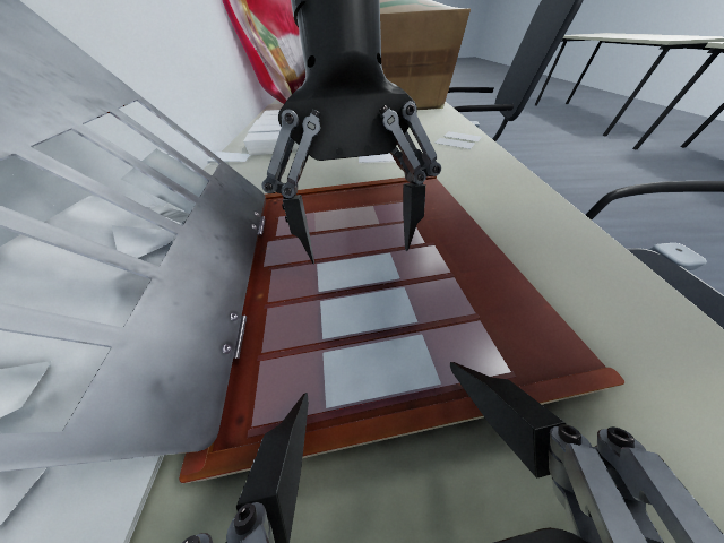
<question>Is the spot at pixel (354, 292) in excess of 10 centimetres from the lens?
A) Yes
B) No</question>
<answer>A) Yes</answer>
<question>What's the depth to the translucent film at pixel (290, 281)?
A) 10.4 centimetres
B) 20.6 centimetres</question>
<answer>B) 20.6 centimetres</answer>
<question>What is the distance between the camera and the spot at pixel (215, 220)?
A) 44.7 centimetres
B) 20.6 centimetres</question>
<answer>B) 20.6 centimetres</answer>
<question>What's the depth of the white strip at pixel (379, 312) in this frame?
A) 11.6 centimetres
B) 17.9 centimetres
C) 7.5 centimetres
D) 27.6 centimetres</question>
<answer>B) 17.9 centimetres</answer>
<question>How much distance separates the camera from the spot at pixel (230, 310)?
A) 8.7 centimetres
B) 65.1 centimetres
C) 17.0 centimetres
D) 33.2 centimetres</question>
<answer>C) 17.0 centimetres</answer>
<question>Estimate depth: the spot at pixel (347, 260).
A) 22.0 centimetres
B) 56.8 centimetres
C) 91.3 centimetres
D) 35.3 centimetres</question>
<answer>A) 22.0 centimetres</answer>
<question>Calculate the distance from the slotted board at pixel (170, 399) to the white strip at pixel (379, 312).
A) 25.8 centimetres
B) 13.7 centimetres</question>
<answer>B) 13.7 centimetres</answer>
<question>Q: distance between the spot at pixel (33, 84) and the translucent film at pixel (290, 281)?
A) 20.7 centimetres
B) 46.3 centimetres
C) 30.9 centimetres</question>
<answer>A) 20.7 centimetres</answer>
